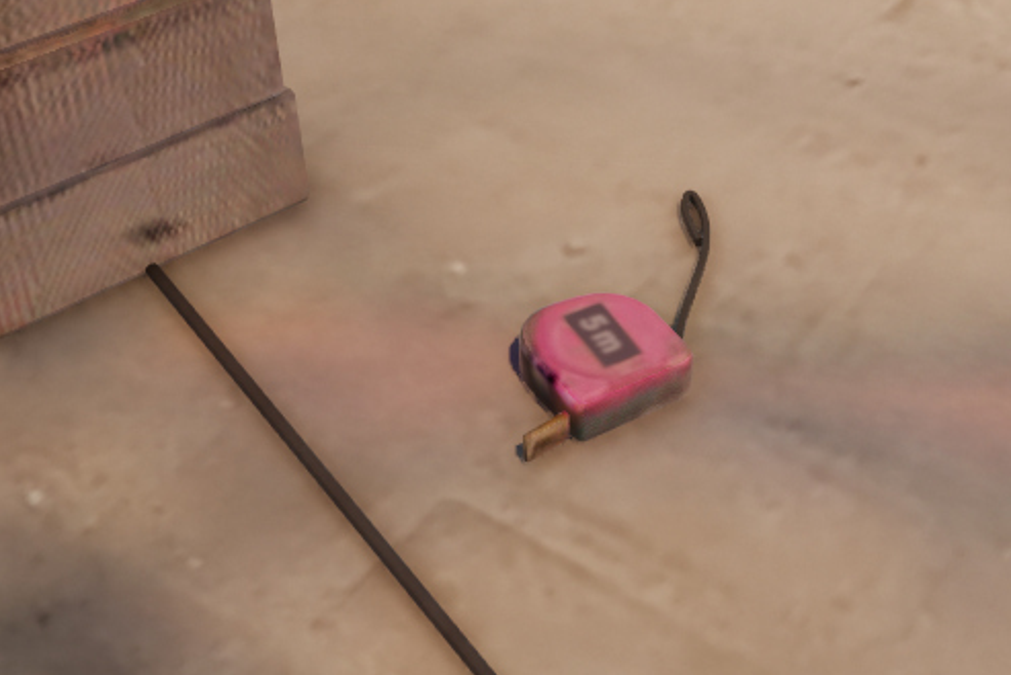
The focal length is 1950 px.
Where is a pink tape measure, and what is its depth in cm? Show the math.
Position in the image: (632, 374)
Opposite edges: (586, 295), (672, 403)
Size in pixels = √((672 − 586)² + (403 − 295)²) = 138 px
Physical size ≈ 6.7 cm
Distance = focal length × physical size / size in pixels = 1950 × 6.7 / 138 = 94.7 cm
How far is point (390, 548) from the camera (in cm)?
84.6
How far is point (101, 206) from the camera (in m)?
0.94
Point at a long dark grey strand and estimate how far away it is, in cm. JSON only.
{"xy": [222, 351], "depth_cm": 93.0}
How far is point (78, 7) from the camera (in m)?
0.87
